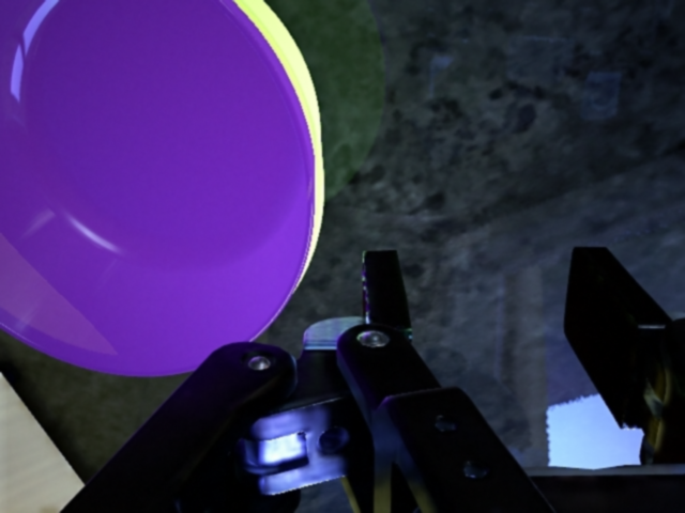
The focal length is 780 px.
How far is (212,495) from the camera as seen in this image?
0.101m

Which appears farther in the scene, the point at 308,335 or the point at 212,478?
the point at 308,335

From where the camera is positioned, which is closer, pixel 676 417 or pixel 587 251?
pixel 676 417

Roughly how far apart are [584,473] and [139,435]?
5.7 centimetres

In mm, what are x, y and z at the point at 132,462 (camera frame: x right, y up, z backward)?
(-26, -25, -96)

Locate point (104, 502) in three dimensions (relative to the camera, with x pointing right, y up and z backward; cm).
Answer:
(-2.7, -2.8, -9.0)

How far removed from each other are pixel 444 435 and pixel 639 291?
0.227 ft

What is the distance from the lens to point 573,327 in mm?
167

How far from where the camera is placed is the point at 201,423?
103 millimetres

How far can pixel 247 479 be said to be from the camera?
4.79 inches

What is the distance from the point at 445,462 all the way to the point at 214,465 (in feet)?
0.100

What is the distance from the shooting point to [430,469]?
0.289ft

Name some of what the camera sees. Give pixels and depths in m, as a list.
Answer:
- yellow bowl (298,78): 0.179 m

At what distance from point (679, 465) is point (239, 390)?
0.059 metres

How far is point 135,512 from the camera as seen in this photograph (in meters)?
0.088

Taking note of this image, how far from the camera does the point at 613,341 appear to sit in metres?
0.145

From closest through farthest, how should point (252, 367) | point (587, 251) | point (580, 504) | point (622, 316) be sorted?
1. point (580, 504)
2. point (252, 367)
3. point (622, 316)
4. point (587, 251)

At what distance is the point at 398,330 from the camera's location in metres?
0.127
